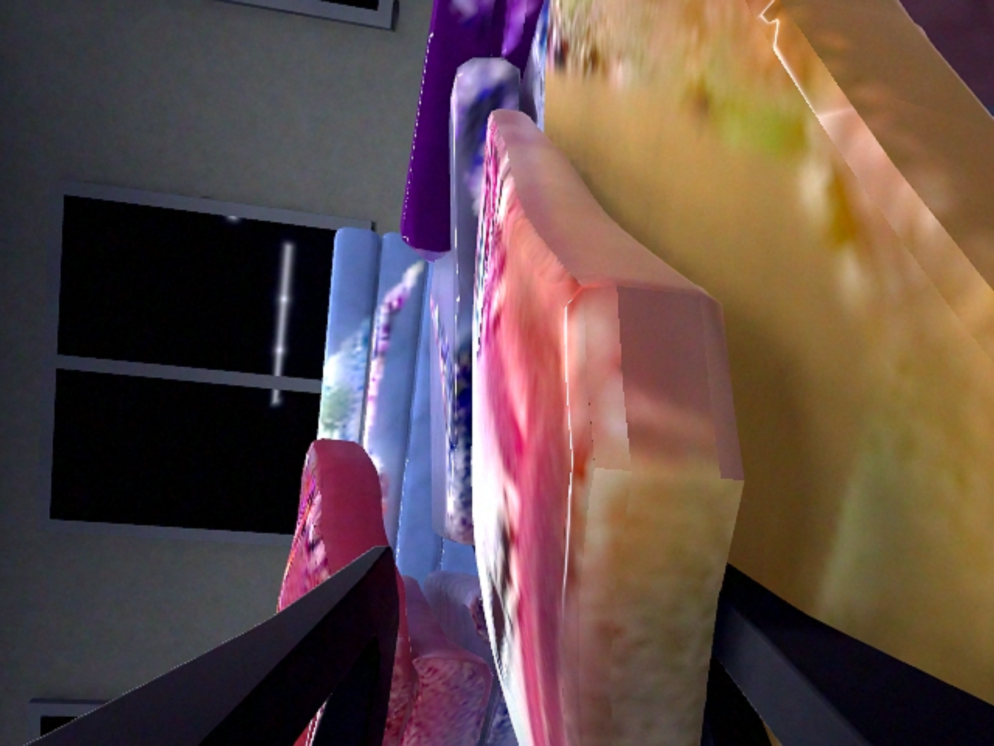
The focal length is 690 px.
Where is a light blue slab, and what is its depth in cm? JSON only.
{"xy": [353, 263], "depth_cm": 82.6}
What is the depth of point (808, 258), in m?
0.086
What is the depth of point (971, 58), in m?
0.110
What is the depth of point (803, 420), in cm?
9.2
